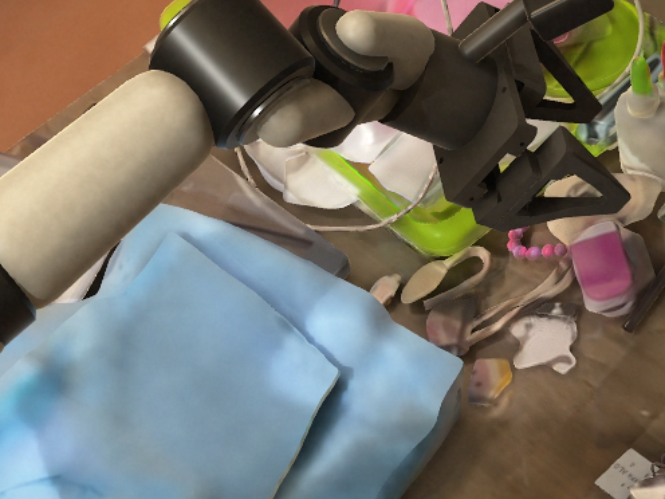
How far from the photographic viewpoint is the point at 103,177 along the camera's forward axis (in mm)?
996

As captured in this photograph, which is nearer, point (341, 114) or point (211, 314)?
point (341, 114)

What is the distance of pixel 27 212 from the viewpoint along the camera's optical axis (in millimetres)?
987

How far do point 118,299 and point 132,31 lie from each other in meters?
1.44

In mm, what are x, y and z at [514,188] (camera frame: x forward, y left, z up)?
(1123, -96, 32)

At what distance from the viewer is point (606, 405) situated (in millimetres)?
1250

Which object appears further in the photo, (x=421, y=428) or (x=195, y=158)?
(x=421, y=428)

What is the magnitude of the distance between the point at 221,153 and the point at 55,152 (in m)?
0.45

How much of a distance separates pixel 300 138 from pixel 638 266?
32.5 cm

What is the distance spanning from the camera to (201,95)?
1014 mm

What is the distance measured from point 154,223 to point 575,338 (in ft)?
0.86

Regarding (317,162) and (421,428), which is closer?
(421,428)

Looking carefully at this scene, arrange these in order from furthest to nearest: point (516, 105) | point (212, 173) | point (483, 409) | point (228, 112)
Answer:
1. point (212, 173)
2. point (483, 409)
3. point (516, 105)
4. point (228, 112)

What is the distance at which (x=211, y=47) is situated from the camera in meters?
1.01

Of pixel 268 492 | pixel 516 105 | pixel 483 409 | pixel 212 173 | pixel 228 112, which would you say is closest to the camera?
pixel 228 112

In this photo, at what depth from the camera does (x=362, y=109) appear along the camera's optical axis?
106.6 cm

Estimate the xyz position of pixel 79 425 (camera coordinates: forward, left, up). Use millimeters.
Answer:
(1186, 140, -98)

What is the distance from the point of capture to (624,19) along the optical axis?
1406 millimetres

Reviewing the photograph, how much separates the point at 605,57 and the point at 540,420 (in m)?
0.27

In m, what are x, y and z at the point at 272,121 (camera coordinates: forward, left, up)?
(1.021, 0.029, 0.061)

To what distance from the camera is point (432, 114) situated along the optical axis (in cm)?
111.2

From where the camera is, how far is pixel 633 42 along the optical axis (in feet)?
4.57

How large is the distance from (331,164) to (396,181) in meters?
0.06
